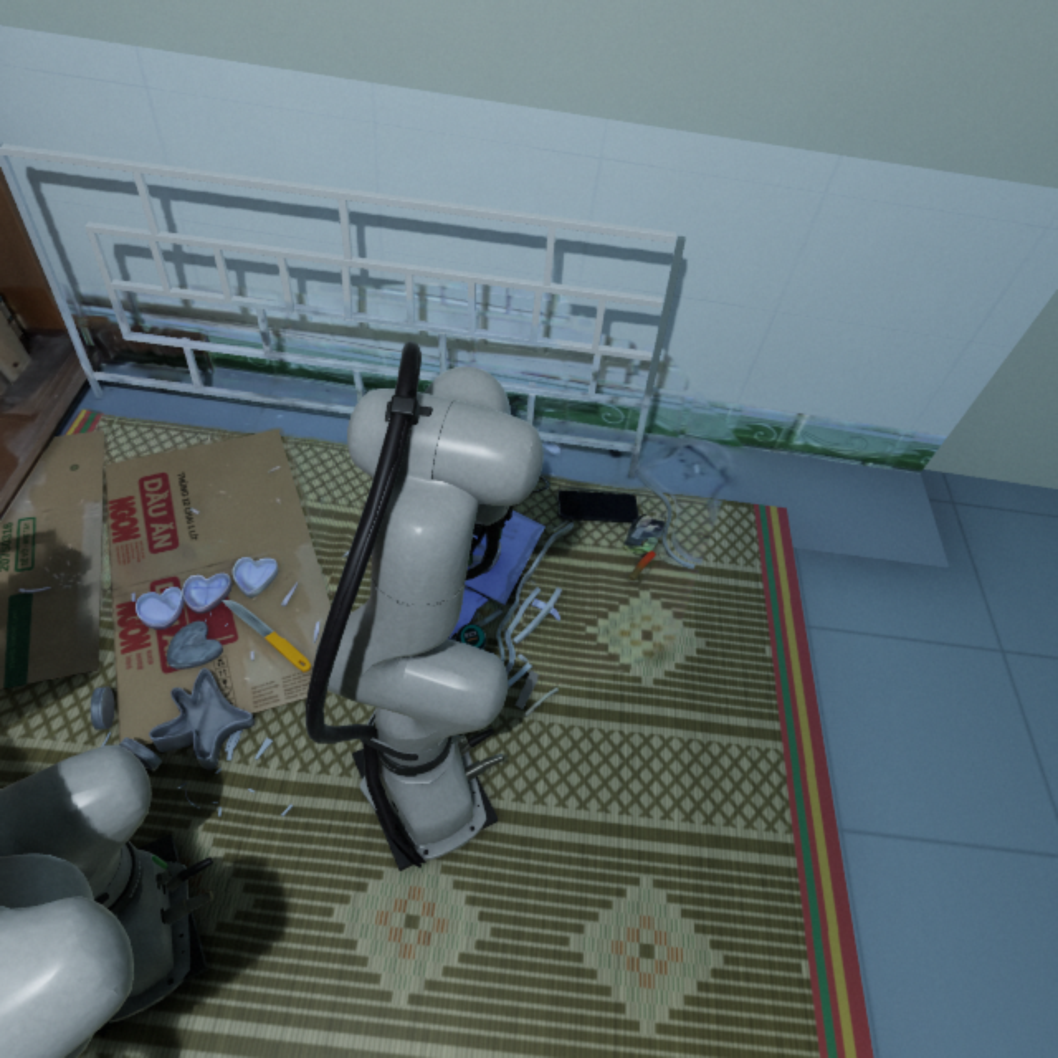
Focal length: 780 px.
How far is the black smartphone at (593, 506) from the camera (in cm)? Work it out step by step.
Actual size: about 17.4 cm
Opposite edges: (558, 504), (638, 509)
Apparent size = sqrt((638 - 558)^2 + (509 - 504)^2) = 80 px
Depth = focal length * actual size / apparent size = 780 * 17.4 / 80 = 169.6 cm
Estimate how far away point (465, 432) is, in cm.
83.8
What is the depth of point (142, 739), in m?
1.28
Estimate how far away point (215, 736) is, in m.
1.27
